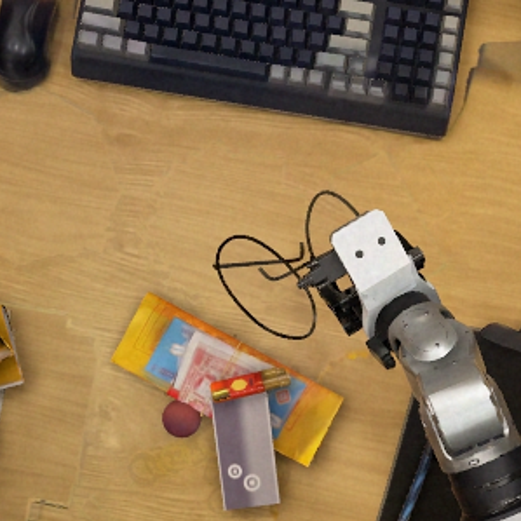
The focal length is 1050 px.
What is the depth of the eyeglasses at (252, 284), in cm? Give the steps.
Real span ≈ 7.6 cm
Endpoints: (221, 281), (310, 292)
Span in the image = √((310 − 221)² + (292 − 281)²) = 90 px
Depth = focal length × real span / span in the image = 1050 × 7.6 / 90 = 88.7 cm
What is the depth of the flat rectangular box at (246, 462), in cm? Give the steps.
Real span ≈ 10.8 cm
Endpoints: (239, 397), (251, 507)
Span in the image = √((251 − 239)² + (507 − 397)²) = 111 px
Depth = focal length × real span / span in the image = 1050 × 10.8 / 111 = 102.2 cm
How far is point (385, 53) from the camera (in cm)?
105.6
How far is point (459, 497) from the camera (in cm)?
74.6
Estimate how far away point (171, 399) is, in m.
1.061
